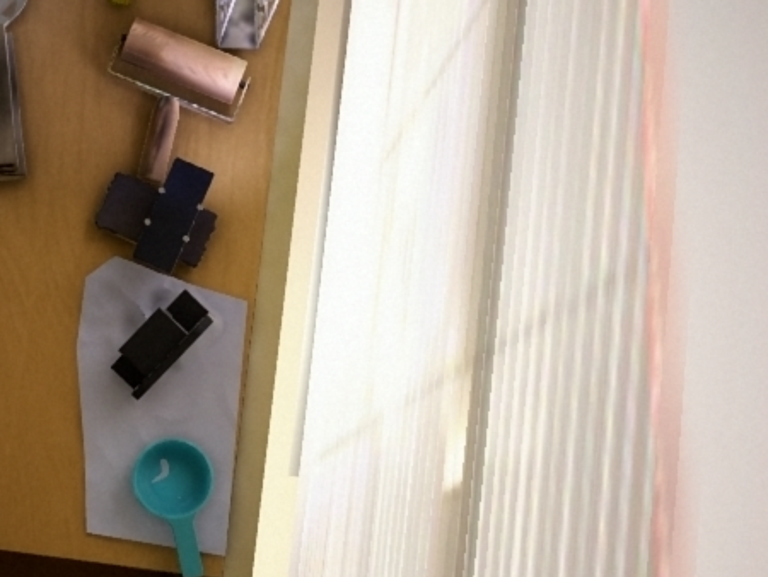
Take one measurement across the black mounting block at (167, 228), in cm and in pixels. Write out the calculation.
Physical size ≈ 10.0 cm
Opposite edges: (151, 266), (195, 165)
Size in pixels = √((195 − 151)² + (266 − 165)²) = 110 px
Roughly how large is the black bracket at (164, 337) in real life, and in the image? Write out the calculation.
Physical size ≈ 9.9 cm
Opposite edges: (122, 379), (199, 303)
Size in pixels = √((199 − 122)² + (379 − 303)²) = 108 px
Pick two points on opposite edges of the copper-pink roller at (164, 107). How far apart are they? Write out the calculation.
Physical size ≈ 13.4 cm
Opposite edges: (138, 174), (192, 39)
Size in pixels = √((192 − 138)² + (174 − 39)²) = 145 px
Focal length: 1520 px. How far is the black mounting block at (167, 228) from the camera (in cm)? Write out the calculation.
Distance from the camera = focal length × physical size / size in pixels = 1520 × 10.0 / 110 = 138.2 cm
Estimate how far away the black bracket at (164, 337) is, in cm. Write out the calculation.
Distance from the camera = focal length × physical size / size in pixels = 1520 × 9.9 / 108 = 139.3 cm
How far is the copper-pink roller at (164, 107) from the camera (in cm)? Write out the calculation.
Distance from the camera = focal length × physical size / size in pixels = 1520 × 13.4 / 145 = 140.5 cm
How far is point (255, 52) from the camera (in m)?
1.446
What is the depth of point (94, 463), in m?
1.375
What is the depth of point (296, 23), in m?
1.482
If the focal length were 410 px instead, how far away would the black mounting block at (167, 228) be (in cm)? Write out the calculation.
Distance from the camera = focal length × physical size / size in pixels = 410 × 10.0 / 110 = 37.3 cm
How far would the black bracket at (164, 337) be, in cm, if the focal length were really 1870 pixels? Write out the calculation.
Distance from the camera = focal length × physical size / size in pixels = 1870 × 9.9 / 108 = 171.4 cm
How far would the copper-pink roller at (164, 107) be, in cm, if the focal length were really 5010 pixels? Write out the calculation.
Distance from the camera = focal length × physical size / size in pixels = 5010 × 13.4 / 145 = 463.0 cm
